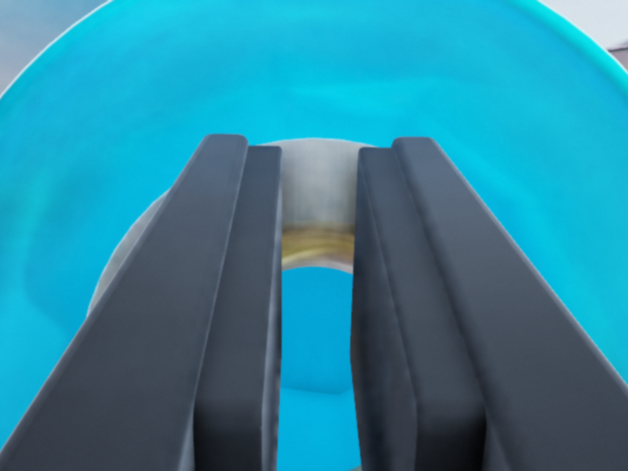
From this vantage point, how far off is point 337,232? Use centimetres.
approximately 8.0 centimetres
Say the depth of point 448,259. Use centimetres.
approximately 4.8 centimetres
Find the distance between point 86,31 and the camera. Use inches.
approximately 2.7 inches
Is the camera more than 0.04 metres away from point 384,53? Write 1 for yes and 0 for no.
1
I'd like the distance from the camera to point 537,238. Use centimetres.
approximately 10.4 centimetres
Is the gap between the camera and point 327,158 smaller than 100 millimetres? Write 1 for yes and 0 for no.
1
